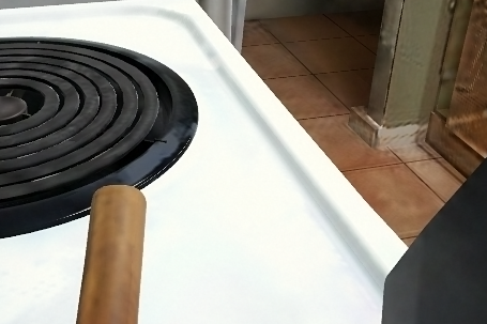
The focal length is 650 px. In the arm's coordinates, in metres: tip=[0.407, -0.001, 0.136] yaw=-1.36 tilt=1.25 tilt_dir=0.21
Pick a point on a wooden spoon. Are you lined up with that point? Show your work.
Wooden spoon: pixel (101, 294)
Going straight down, the gripper lands: below the picture
Gap right in the picture ≈ -0.014 m
Gap up in the picture ≈ 0.040 m
Picture right, in the arm's axes = (cos(yaw), sin(yaw)) = (cos(-1.36), sin(-1.36)) = (0.209, -0.978)
Picture up, in the arm's axes = (-sin(yaw), cos(yaw)) = (0.978, 0.209)
Move = gap right × picture right + gap up × picture up = -0.014 × (0.209, -0.978) + 0.040 × (0.978, 0.209) = (0.036, 0.022) m
Target = tip + move = (0.407, -0.001) + (0.036, 0.022) = (0.443, 0.021) m
Distance to move = √(0.036² + 0.022²) = 0.042 m
Lined up (within 0.02 m)? 0.042 ≥ 0.02, so no
